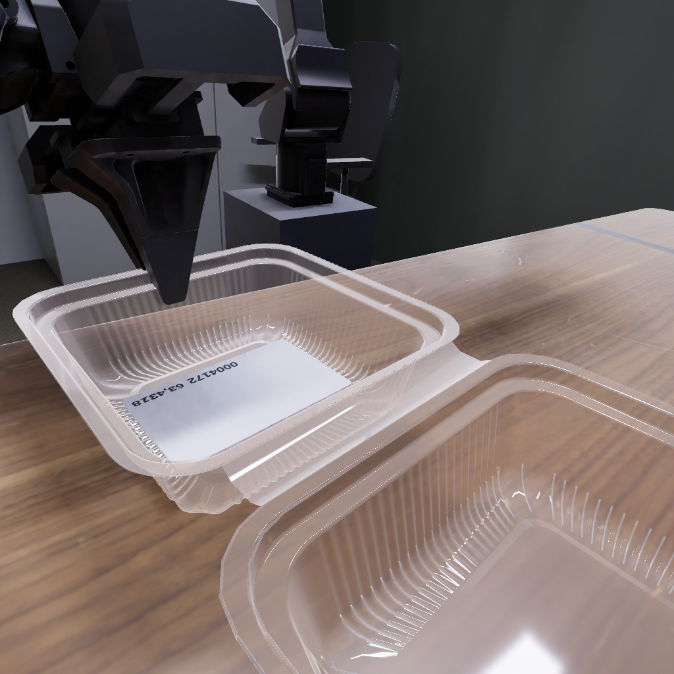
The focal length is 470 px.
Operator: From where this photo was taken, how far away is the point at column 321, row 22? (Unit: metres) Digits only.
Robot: 0.498
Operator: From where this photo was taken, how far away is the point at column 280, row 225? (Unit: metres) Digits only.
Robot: 0.509
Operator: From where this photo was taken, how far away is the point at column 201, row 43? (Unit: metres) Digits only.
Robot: 0.143
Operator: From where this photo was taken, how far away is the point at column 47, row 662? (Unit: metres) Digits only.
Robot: 0.128
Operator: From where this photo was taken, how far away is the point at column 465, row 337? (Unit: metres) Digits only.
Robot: 0.305
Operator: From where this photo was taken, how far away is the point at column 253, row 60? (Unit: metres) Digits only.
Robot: 0.155
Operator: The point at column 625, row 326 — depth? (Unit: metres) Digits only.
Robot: 0.336
